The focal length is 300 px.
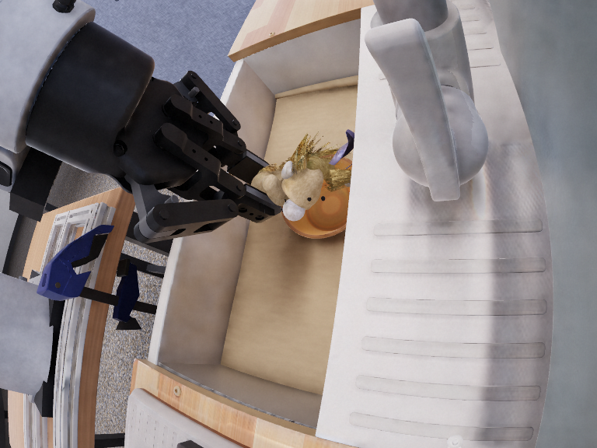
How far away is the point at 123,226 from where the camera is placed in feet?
1.027

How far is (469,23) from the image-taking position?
159 millimetres

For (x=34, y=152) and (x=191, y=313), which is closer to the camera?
(x=34, y=152)

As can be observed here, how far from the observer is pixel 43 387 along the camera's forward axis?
0.224 meters

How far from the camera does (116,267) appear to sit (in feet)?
0.989

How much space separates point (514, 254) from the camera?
0.350ft

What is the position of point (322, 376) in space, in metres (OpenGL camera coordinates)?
(0.019, -0.121, -0.217)

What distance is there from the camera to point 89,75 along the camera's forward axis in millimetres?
98

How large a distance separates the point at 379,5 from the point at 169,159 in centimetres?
12.6

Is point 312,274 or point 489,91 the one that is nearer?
point 489,91

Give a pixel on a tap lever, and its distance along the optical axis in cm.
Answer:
(442, 141), 6.8 cm

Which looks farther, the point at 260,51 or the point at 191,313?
the point at 260,51

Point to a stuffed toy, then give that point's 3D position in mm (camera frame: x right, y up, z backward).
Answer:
(279,183), at (-13, 27, -200)

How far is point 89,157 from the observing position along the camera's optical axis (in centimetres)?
12.0

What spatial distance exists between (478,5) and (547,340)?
23.3 centimetres

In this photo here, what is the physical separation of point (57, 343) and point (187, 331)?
0.197 meters

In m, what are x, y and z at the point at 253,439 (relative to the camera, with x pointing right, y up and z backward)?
(-0.024, -0.116, -0.132)

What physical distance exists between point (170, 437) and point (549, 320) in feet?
0.699

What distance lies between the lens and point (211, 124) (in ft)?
0.590
